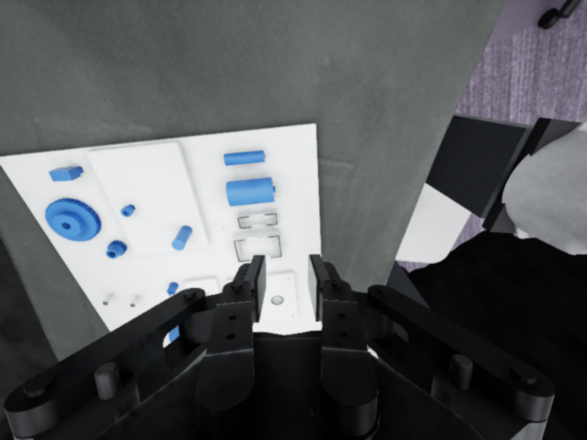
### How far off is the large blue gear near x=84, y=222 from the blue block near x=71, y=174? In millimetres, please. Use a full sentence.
The 3D distance between the blue block near x=71, y=174 and the large blue gear near x=84, y=222 comes to 74 millimeters.

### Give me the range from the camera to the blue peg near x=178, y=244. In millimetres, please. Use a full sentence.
Seen from the camera, the blue peg near x=178, y=244 lies at a depth of 321 millimeters.

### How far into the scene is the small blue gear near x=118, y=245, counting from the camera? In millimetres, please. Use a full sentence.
The distance from the camera to the small blue gear near x=118, y=245 is 360 millimeters.

